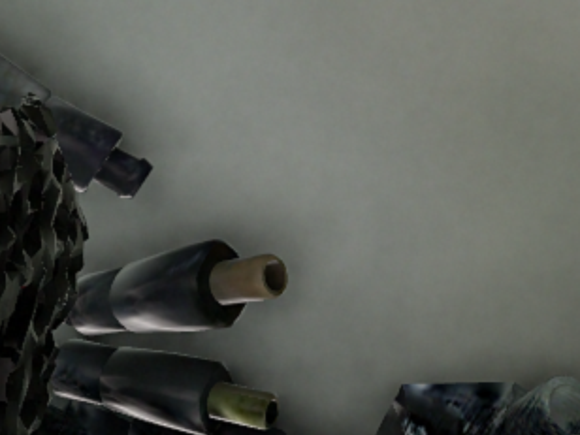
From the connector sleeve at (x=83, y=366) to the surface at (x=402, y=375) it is 3.3 inches.
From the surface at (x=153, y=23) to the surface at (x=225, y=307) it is 2.6 inches.
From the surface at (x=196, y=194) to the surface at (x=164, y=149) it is 0.5 inches.
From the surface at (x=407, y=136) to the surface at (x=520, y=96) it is 1.0 inches.
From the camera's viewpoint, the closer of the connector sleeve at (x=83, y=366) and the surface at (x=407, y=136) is the surface at (x=407, y=136).
